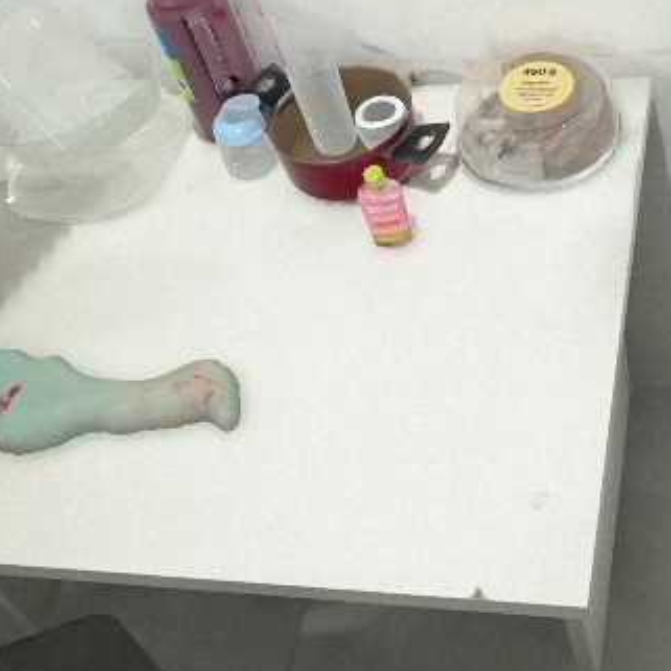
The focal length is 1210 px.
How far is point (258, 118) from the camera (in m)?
1.480
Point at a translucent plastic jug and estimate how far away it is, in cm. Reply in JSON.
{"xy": [7, 40], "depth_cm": 145.5}
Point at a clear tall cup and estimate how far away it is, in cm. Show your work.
Position in the image: (333, 128)
Opposite edges: (304, 50), (339, 154)
Size in the image = sqrt((339 - 304)^2 + (154 - 50)^2) = 110 px
Real size ≈ 13.3 cm
Distance = focal length * real size / size in the image = 1210 * 13.3 / 110 = 146.3 cm
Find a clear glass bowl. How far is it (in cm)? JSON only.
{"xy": [65, 143], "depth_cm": 147.4}
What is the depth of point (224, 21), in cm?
147.2
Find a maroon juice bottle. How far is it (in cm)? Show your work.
Position in the image: (205, 82)
Opposite edges: (169, 62), (243, 33)
Size in the image = sqrt((243 - 169)^2 + (62 - 33)^2) = 79 px
Real size ≈ 9.8 cm
Distance = focal length * real size / size in the image = 1210 * 9.8 / 79 = 150.1 cm
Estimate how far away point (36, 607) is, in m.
1.904
